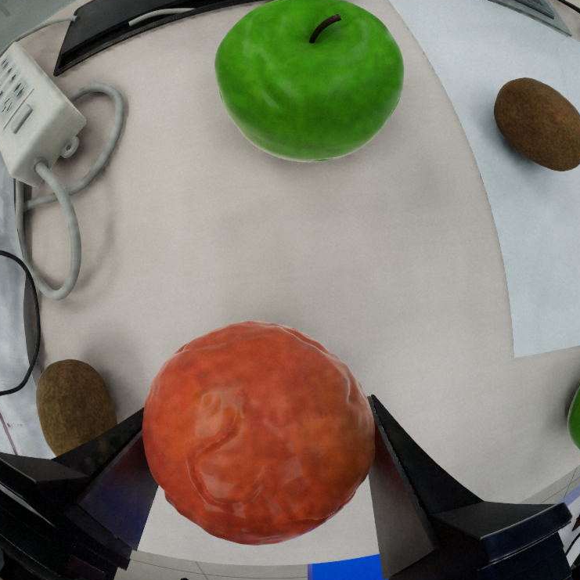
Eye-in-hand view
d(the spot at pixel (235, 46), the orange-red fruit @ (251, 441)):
122 mm.
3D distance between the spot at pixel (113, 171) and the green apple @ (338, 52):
149 mm.
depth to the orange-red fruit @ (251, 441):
55 mm.
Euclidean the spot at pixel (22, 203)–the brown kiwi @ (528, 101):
334 mm.
